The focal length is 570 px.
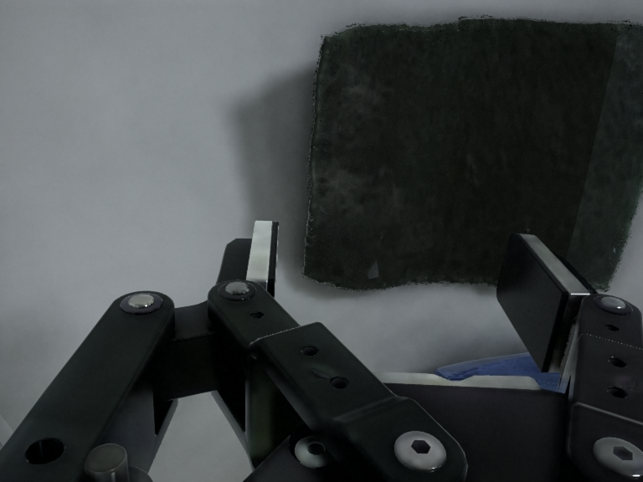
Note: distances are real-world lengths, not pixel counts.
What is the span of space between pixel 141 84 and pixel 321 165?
0.272 feet

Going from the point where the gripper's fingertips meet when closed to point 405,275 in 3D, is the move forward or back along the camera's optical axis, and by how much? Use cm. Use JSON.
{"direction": "forward", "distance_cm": 9.9}

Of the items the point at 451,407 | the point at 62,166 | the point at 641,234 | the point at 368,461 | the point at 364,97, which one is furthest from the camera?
the point at 641,234

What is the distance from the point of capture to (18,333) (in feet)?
0.929

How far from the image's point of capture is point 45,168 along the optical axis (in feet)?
0.819

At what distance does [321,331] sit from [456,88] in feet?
0.549

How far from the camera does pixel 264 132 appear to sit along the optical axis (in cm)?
24.8

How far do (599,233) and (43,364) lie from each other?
0.275 metres

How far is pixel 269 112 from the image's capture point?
24.4 cm

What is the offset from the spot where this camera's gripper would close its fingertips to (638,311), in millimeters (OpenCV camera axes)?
(47, 13, -50)

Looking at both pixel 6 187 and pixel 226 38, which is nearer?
pixel 226 38

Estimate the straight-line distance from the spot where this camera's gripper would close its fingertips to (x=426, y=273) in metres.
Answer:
0.108

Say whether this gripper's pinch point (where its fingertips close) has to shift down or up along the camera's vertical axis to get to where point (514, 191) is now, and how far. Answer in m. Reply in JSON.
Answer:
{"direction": "up", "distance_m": 0.024}

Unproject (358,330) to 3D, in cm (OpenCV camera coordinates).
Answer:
(1.9, 4.6, 29.2)

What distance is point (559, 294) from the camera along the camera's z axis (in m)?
0.130

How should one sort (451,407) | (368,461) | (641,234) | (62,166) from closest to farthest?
(368,461), (451,407), (62,166), (641,234)

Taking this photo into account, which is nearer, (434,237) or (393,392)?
(393,392)

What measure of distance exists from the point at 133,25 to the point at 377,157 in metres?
0.110

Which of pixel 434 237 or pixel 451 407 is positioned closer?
pixel 451 407

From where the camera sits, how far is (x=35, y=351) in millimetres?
288

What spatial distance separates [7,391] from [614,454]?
0.305 m

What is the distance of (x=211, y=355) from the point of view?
11.3 centimetres

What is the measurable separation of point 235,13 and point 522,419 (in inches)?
7.60

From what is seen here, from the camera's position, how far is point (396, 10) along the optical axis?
0.754 ft

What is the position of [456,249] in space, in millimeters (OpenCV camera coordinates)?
(63, 4, 268)

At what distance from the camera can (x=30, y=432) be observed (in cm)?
7.8

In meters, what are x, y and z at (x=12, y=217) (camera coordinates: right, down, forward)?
(-0.139, -0.010, 0.258)
